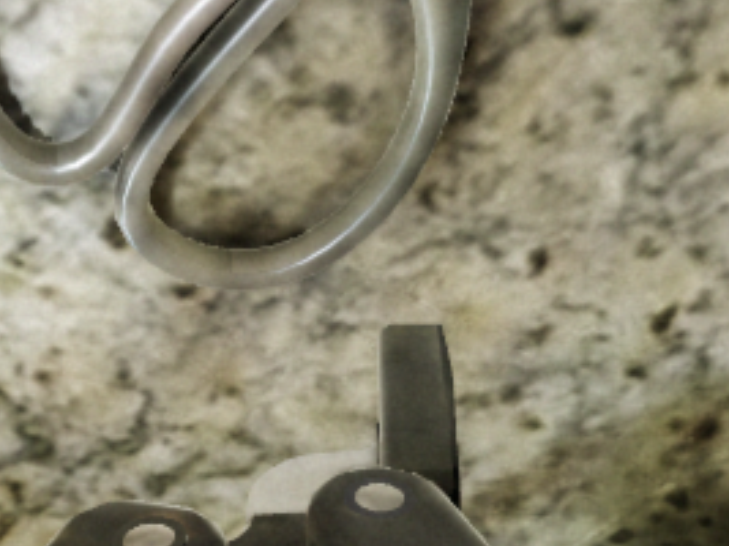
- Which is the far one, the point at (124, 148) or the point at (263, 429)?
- the point at (263, 429)
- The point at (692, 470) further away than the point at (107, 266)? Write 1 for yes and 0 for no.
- 1
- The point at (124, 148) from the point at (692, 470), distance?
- approx. 0.152 metres
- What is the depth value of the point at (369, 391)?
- approx. 0.305 metres
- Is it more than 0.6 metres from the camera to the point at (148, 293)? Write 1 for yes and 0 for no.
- 0
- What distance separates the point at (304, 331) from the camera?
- approx. 0.293 metres
